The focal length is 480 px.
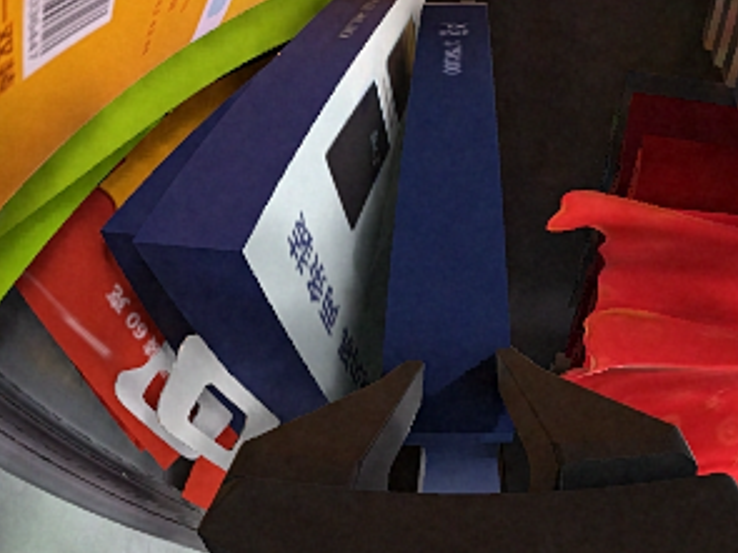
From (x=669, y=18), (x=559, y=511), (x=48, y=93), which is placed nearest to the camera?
(x=559, y=511)

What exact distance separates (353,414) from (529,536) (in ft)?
0.12

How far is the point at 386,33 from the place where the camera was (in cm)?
17.0

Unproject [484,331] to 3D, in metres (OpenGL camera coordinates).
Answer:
(0.029, -0.014, -0.118)

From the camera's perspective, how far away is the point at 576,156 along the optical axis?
48.7 centimetres

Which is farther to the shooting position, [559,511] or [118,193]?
[118,193]

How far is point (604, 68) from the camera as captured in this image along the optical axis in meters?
0.40

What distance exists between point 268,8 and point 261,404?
15.4cm

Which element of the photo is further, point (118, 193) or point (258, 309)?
point (118, 193)

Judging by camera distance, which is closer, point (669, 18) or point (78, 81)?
point (78, 81)

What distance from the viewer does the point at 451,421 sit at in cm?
10.8

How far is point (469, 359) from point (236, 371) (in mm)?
71

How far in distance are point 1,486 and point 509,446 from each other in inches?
12.91

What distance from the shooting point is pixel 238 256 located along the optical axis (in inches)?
3.76

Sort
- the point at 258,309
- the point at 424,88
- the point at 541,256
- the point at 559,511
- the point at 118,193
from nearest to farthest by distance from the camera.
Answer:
the point at 559,511
the point at 258,309
the point at 118,193
the point at 424,88
the point at 541,256

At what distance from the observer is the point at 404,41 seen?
0.20 metres

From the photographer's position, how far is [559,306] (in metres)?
0.70

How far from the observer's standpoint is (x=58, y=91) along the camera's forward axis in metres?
0.08

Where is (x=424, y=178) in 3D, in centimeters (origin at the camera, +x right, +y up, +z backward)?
(1.7, 3.1, -14.7)

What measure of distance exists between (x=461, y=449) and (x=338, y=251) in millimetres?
67

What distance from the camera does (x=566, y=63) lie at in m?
0.41

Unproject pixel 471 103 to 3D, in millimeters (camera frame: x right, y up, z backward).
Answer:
(36, 63, -163)

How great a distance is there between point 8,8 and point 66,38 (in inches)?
0.81
